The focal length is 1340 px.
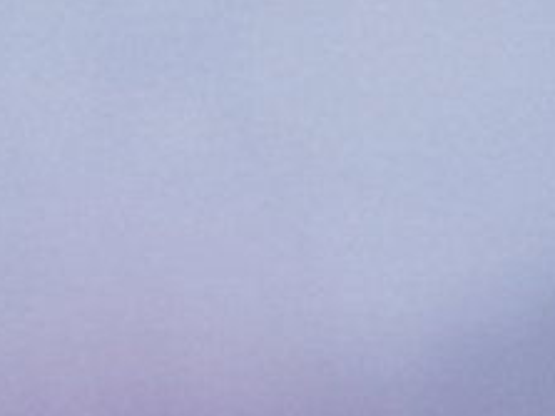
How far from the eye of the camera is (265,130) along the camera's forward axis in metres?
0.13

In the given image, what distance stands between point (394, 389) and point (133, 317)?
1.08 inches

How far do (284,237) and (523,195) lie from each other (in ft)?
0.08

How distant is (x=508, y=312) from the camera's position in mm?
134

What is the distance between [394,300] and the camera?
13.3 centimetres

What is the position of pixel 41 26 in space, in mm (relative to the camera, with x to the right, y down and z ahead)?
(-22, -17, 125)

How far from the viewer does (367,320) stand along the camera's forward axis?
0.439 feet

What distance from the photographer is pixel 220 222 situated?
13.1cm

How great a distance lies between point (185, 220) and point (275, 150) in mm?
11

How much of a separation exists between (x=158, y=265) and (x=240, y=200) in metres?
0.01

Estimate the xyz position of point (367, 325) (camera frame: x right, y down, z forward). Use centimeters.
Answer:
(0.9, 1.2, 13.4)

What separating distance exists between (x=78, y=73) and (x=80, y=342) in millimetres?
27

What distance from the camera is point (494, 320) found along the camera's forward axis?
0.13 metres

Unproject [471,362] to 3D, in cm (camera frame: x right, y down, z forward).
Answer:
(2.0, 1.6, 13.5)

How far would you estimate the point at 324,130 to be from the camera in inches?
5.06

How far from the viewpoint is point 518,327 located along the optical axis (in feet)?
0.44

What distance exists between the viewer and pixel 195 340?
0.13 metres
